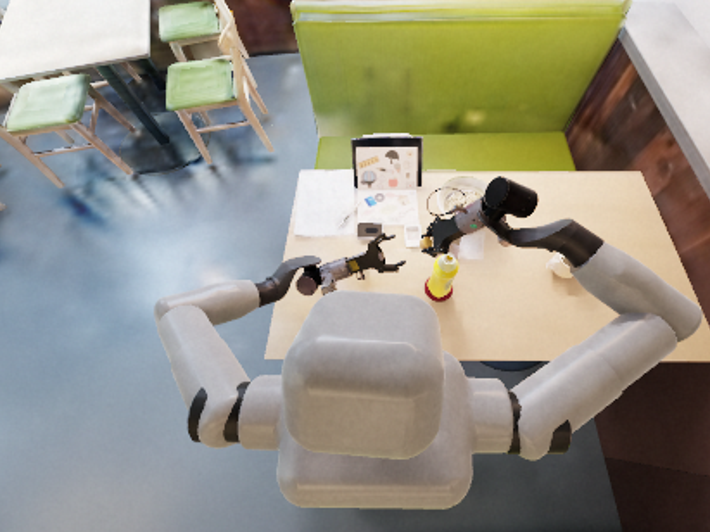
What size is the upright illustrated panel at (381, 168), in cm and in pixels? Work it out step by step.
Real span ~ 21.2 cm
Opposite edges: (358, 168), (416, 168)
Span in pixels = 416 - 358 = 58 px
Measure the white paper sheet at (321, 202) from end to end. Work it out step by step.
Real span ~ 20.7 cm
Opposite edges: (297, 202), (354, 202)
Span in pixels = 354 - 297 = 57 px
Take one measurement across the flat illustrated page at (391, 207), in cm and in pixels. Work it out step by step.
Real span ~ 21.6 cm
Opposite edges: (358, 207), (417, 207)
Span in pixels = 417 - 358 = 59 px
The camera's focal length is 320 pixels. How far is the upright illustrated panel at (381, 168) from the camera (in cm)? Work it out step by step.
Depth = focal length * real span / span in pixels = 320 * 21.2 / 58 = 117.0 cm
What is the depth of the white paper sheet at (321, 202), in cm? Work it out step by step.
Depth = focal length * real span / span in pixels = 320 * 20.7 / 57 = 116.2 cm
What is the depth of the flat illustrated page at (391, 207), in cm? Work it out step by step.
Depth = focal length * real span / span in pixels = 320 * 21.6 / 59 = 117.2 cm
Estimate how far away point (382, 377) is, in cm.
26.5
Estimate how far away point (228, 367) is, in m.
0.513
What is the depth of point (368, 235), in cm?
110.0
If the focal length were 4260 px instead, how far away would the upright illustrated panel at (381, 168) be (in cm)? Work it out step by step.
Depth = focal length * real span / span in pixels = 4260 * 21.2 / 58 = 1557.1 cm
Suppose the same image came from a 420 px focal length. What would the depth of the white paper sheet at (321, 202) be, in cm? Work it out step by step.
Depth = focal length * real span / span in pixels = 420 * 20.7 / 57 = 152.5 cm
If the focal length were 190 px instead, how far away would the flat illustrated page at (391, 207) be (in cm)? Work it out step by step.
Depth = focal length * real span / span in pixels = 190 * 21.6 / 59 = 69.6 cm
